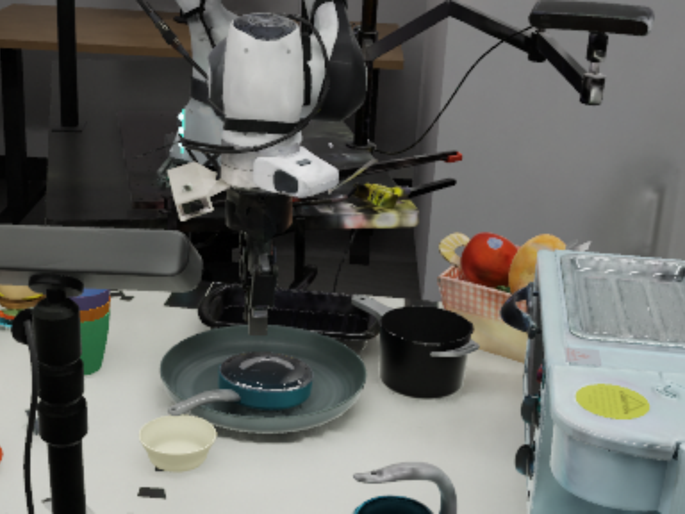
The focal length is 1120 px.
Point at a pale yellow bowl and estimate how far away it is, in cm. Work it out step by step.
Pixel: (184, 436)
Edges: (140, 444), (214, 444)
Span in the image = 214 - 140 = 74 px
Actual span ≈ 7.8 cm
Depth = focal length × actual span / span in the image = 1120 × 7.8 / 74 = 118.1 cm
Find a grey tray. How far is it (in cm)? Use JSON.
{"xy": [594, 291], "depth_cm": 120.8}
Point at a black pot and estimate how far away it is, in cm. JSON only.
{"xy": [409, 368], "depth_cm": 135.9}
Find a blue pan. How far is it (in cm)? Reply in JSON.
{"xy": [255, 398], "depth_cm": 130.0}
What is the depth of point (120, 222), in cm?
176.6
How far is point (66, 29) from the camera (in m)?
2.165
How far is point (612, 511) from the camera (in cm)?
105.5
